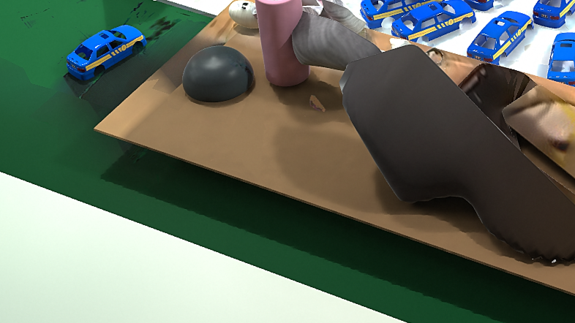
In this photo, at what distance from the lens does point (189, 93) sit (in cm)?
368.2

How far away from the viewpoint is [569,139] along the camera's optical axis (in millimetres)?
3460

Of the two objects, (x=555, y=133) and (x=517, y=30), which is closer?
(x=555, y=133)

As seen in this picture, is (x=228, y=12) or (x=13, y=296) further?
(x=228, y=12)

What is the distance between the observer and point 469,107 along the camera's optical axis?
340.1cm

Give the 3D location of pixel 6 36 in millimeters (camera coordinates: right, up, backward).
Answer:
(-448, 200, -3985)

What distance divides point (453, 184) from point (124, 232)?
49.4 centimetres

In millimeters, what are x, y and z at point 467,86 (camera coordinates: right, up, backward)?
(260, 109, -3606)

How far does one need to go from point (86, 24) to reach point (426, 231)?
2.785 feet

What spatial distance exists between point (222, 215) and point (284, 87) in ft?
0.774

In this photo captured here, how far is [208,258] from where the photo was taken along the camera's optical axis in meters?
3.481

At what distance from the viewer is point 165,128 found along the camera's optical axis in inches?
143.18

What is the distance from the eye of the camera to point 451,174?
11.054 ft

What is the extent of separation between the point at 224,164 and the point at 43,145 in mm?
340

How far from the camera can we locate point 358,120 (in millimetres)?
3422

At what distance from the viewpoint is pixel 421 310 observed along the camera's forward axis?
10.994ft

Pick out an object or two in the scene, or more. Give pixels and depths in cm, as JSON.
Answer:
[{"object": "pink hollow cylinder", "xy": [273, 29], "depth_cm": 361.3}, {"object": "dark irregular sheet", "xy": [467, 130], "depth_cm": 338.5}, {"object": "flat brown rectangular sheet", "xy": [551, 124], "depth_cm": 348.7}]
